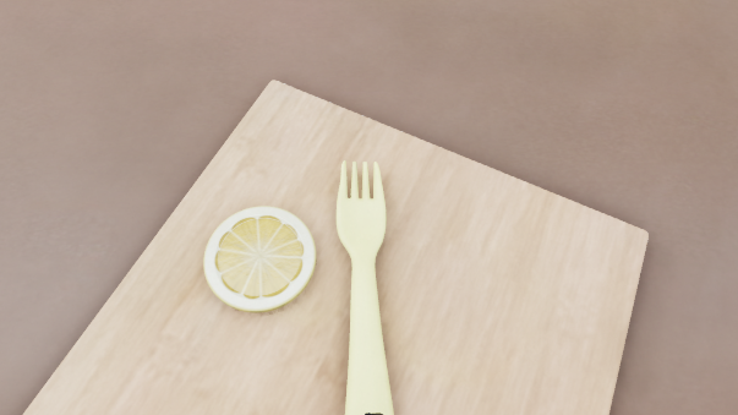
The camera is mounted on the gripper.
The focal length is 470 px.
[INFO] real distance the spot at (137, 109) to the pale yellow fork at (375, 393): 232 mm
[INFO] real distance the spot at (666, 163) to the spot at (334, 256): 218 mm
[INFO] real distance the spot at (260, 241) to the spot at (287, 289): 30 mm
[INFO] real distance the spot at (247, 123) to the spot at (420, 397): 181 mm
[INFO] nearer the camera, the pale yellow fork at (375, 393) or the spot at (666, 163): the pale yellow fork at (375, 393)
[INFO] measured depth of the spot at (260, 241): 245 mm
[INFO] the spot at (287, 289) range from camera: 235 mm
